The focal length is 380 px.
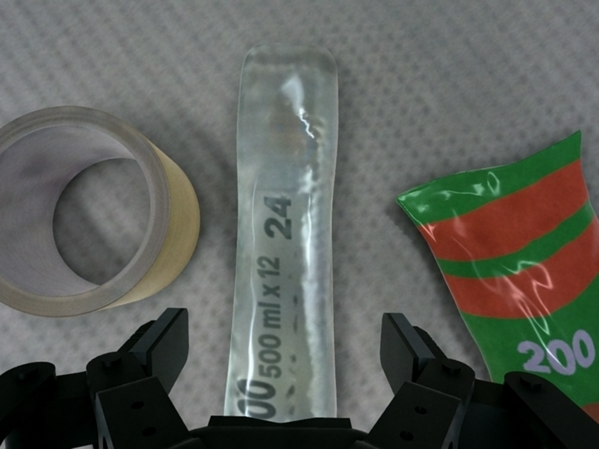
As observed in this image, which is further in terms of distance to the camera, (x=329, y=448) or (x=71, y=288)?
(x=71, y=288)

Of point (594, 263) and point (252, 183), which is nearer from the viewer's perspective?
point (252, 183)

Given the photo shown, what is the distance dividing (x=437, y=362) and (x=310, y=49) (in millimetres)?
140

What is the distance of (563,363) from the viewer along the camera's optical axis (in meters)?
0.169

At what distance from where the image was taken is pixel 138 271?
6.09 inches

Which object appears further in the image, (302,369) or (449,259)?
(449,259)

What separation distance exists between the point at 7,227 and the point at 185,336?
0.342 ft

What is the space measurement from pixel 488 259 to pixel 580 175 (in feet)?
0.255

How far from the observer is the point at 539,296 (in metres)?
0.174

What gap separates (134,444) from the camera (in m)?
0.065

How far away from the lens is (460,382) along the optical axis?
0.314 ft

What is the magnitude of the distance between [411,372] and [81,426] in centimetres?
9.0

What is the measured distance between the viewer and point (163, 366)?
119 mm

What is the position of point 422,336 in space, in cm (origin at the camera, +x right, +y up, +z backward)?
(4.3, -4.0, -13.2)

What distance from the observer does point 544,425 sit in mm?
81

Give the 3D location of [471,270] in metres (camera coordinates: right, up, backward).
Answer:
(0.086, -0.023, -0.187)

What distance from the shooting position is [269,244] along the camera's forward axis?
163 millimetres

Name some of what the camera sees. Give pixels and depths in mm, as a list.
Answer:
- clear plastic bottle (298, 343): 158 mm
